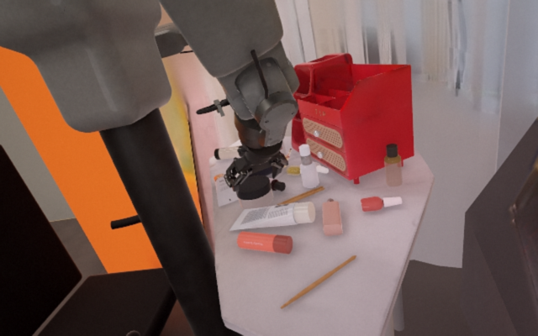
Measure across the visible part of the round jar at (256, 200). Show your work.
Physical size ~ 7.8 cm
Opposite edges: (240, 205), (273, 196)
Apparent size = sqrt((273 - 240)**2 + (205 - 196)**2) = 34 px
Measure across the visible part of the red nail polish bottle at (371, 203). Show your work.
Physical size ~ 4.0 cm
Opposite edges: (361, 205), (383, 202)
Apparent size = sqrt((383 - 361)**2 + (205 - 202)**2) = 22 px
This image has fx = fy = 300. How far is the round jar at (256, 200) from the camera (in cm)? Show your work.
Depth = focal length * physical size / apparent size = 300 * 7.8 / 34 = 68.8 cm
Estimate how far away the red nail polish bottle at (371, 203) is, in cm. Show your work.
Depth = focal length * physical size / apparent size = 300 * 4.0 / 22 = 54.5 cm
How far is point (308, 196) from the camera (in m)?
0.693
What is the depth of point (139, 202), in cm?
66.3
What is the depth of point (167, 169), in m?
0.658
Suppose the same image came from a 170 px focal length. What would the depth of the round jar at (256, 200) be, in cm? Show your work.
Depth = focal length * physical size / apparent size = 170 * 7.8 / 34 = 39.0 cm
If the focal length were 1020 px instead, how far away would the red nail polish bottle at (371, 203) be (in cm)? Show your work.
Depth = focal length * physical size / apparent size = 1020 * 4.0 / 22 = 185.5 cm
